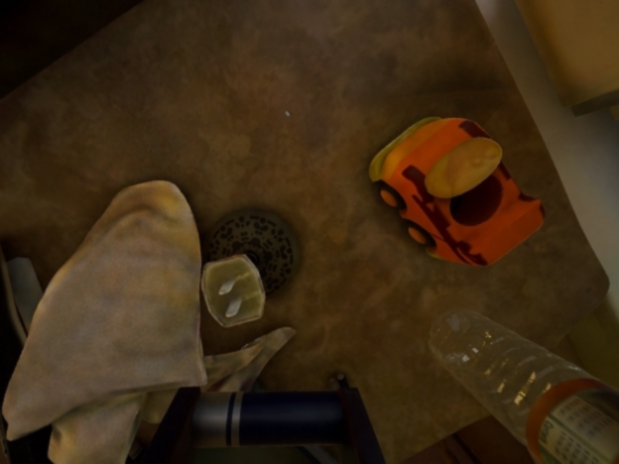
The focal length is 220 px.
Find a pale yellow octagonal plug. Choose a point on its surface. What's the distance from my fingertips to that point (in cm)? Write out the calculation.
Where the fingertips would meet: at (269, 401), depth ≈ 8.1 cm
Pale yellow octagonal plug: at (237, 302), depth ≈ 12.6 cm
Ahead = object depth - fingertip depth = 12.6 - 8.1 = 4.5 cm
Right of the fingertips ≈ -2.1 cm
Down from the fingertips ≈ -2.1 cm
Distance = √(ahead² + right² + down²) = √(4.5² + (-2.1)² + (-2.1)²) = 5.4 cm
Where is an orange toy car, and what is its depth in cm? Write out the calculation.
Location: (434, 187)
Opposite edges: (407, 128), (503, 254)
Span in pixels = √((503 - 407)² + (254 - 128)²) = 158 px
Real span ≈ 12.0 cm
Distance = focal length × real span / span in pixels = 220 × 12.0 / 158 = 16.7 cm
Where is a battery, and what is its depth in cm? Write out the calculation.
Location: (314, 419)
Opposite edges: (192, 420), (343, 417)
Span in pixels = √((343 - 192)² + (420 - 417)²) = 151 px
Real span ≈ 4.7 cm
Distance = focal length × real span / span in pixels = 220 × 4.7 / 151 = 6.8 cm
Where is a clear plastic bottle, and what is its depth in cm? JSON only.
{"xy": [467, 340], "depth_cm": 18.6}
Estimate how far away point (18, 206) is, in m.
0.213
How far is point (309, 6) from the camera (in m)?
0.199
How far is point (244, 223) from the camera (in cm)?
20.6
